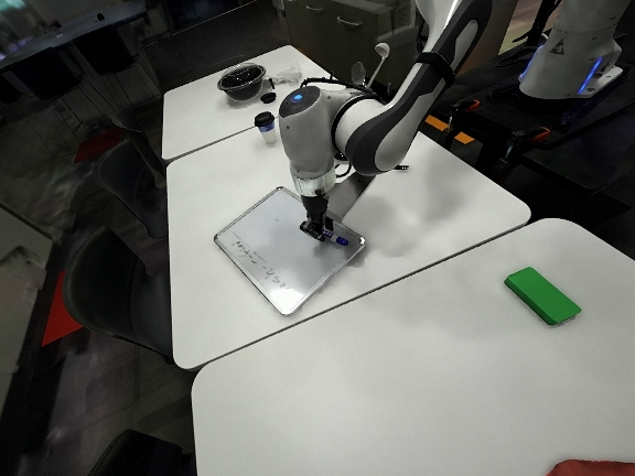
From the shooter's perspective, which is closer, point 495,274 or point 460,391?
point 460,391

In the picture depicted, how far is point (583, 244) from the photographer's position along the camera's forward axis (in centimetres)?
62.4

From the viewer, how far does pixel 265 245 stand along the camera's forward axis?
2.344 ft

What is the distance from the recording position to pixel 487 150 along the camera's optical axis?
0.920 meters

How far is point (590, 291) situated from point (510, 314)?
0.151 metres

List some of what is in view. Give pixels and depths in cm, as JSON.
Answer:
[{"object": "crumpled translucent sheet", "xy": [287, 74], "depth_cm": 140.8}, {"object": "small whiteboard", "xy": [261, 244], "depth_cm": 71.8}, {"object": "black bowl", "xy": [239, 95], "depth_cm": 126.6}, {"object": "green block", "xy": [547, 298], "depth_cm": 54.3}]

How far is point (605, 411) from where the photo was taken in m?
0.452

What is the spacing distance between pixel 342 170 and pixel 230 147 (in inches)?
20.52

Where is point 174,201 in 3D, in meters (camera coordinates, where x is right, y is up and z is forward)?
(-0.541, 0.140, 0.914)

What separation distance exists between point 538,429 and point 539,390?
2.26 inches

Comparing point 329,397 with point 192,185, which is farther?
point 192,185

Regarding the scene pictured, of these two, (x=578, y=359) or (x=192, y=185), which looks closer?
(x=578, y=359)

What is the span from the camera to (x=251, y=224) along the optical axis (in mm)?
769

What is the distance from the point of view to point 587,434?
43.7 centimetres

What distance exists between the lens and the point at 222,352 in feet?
1.843

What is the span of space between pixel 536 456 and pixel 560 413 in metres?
0.078

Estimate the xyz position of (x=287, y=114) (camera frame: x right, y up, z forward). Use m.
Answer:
(-0.052, 0.195, 0.405)

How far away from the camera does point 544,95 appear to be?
2.528 ft
